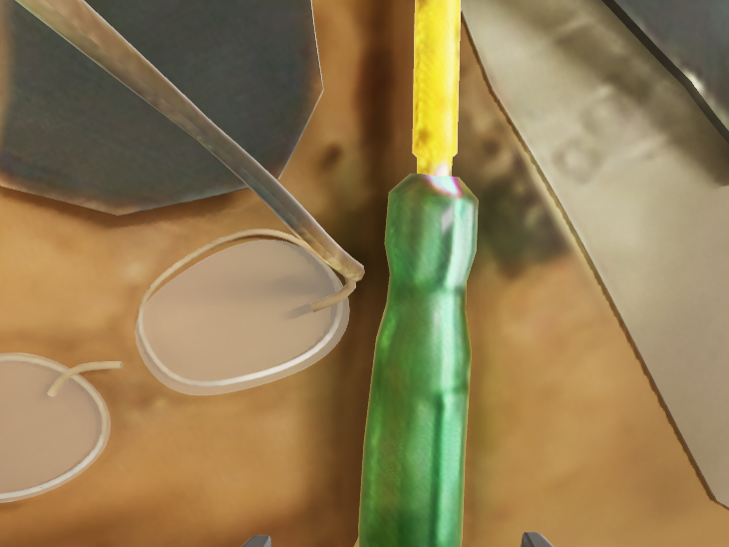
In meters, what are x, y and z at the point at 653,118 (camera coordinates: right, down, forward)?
(0.074, -0.039, 0.152)

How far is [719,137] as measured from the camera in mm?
151

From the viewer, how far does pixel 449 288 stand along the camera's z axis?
134 millimetres

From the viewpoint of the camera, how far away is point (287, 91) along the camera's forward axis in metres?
0.138

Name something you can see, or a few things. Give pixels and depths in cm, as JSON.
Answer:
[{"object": "green screwdriver", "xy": [413, 477], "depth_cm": 13.4}, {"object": "dark metal bracket", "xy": [678, 18], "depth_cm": 13.6}, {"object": "eyeglasses", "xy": [290, 309], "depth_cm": 15.8}]

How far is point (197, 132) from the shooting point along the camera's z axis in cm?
7.4

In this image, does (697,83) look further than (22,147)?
No

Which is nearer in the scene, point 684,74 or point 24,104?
point 684,74

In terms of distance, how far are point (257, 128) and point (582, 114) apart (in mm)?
81

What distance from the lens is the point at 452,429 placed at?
0.446 feet

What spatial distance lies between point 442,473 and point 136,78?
106 mm

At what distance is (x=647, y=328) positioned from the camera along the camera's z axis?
0.509ft

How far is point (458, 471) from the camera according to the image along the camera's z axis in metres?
0.138

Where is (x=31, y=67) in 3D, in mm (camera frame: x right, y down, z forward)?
(-80, -50, 156)

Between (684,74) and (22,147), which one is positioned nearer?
(684,74)

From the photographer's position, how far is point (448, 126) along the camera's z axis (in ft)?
0.437

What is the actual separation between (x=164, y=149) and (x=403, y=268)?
0.064 meters

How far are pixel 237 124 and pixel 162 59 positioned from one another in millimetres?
24
